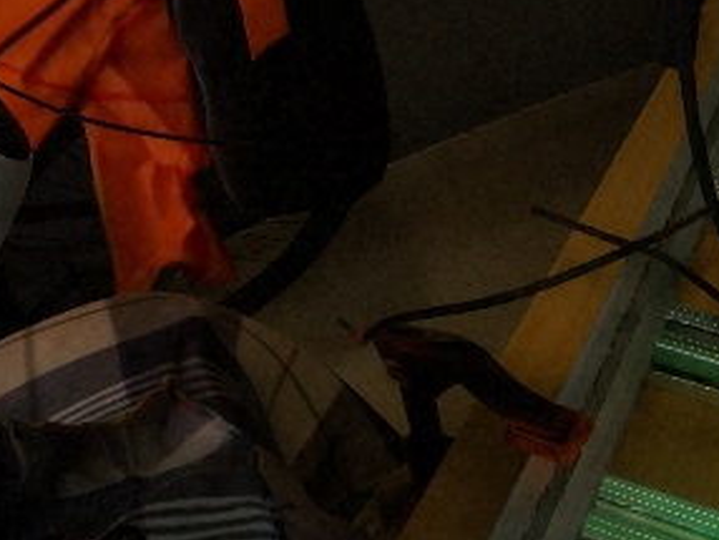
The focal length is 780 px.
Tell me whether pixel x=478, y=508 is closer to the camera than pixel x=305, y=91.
Yes.
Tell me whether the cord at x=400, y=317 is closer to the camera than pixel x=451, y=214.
Yes.
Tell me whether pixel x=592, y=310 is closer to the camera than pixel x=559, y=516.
No.
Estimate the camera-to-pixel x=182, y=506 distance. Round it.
Roughly 37 cm.
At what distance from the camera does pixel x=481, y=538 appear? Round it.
Roughly 38 cm.
